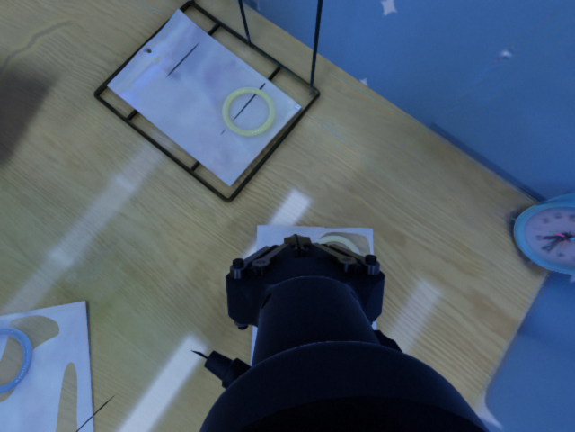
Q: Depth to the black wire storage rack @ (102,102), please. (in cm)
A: 30.1 centimetres.
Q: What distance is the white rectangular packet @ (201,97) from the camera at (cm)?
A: 30.2 centimetres.
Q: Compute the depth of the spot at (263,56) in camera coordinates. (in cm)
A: 31.9 centimetres.
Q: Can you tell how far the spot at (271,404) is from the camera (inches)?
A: 1.4 inches.
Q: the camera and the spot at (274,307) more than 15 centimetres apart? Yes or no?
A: No.
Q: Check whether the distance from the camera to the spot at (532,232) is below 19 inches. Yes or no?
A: Yes.
